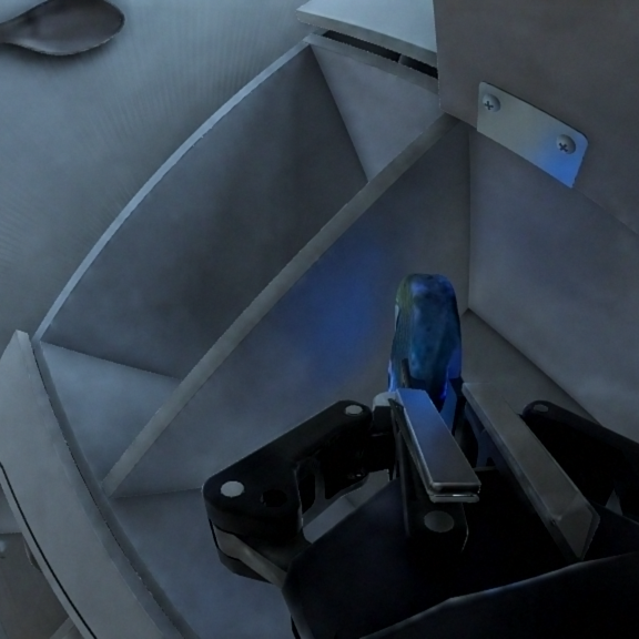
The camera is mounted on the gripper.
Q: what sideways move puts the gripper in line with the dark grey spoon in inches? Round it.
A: 8 inches left
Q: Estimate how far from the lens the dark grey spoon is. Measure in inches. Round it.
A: 5 inches
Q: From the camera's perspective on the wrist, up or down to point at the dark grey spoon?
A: Up
